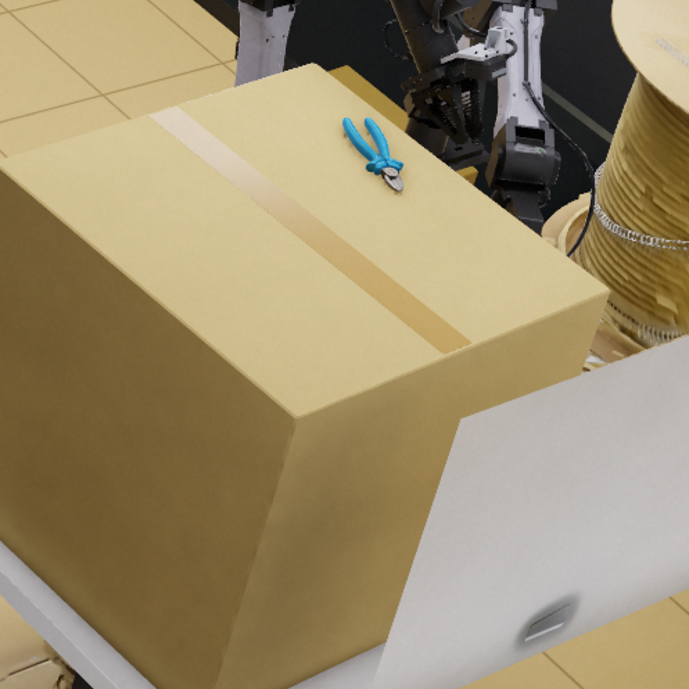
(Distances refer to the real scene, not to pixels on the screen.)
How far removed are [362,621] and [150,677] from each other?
0.893 feet

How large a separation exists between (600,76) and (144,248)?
249.7cm

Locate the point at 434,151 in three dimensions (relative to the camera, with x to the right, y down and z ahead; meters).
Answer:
(0.128, -0.274, 5.020)

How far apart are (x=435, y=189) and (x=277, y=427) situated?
1.726 ft

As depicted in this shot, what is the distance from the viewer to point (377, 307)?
4.066 metres

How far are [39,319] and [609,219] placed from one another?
3.595ft

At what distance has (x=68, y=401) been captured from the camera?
4139mm

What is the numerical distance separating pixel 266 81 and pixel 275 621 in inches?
28.07

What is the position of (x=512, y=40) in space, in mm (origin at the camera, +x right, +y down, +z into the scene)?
(212, -384, 4454)

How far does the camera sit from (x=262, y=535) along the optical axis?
396.3 cm

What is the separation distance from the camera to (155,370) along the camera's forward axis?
4.009 metres

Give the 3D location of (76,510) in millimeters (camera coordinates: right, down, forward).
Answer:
(-317, 197, 4186)

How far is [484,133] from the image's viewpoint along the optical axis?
663.7cm

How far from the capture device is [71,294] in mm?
4079

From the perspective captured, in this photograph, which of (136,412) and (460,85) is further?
(460,85)

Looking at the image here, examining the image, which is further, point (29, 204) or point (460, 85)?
point (460, 85)

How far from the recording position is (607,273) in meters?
4.961

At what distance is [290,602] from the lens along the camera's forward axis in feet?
13.459

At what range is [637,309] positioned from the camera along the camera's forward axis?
16.179ft

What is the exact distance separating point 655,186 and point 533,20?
33.9 centimetres
